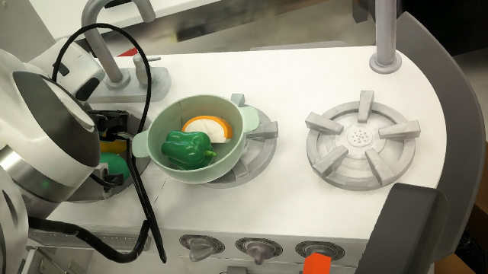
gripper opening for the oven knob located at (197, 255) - 3 centimetres.
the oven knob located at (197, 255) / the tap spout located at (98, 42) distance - 32 centimetres.
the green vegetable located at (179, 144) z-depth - 63 centimetres.
